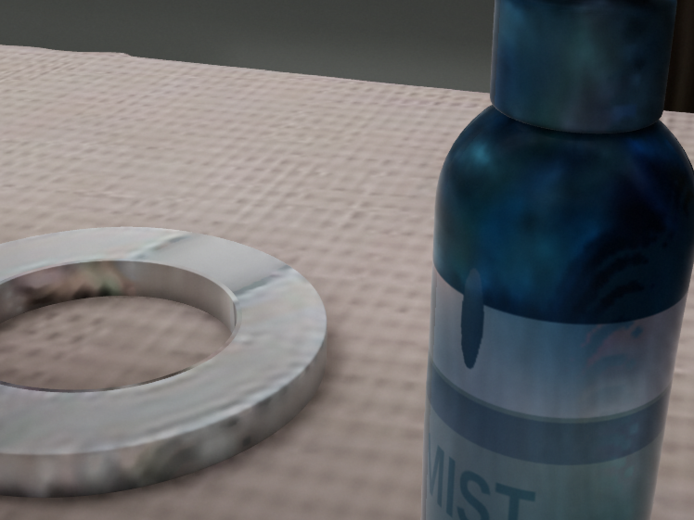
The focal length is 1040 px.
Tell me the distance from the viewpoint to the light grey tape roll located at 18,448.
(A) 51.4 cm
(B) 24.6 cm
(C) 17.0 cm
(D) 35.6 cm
B
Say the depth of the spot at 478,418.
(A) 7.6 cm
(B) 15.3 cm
B
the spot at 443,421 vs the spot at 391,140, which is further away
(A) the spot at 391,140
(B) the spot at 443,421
A
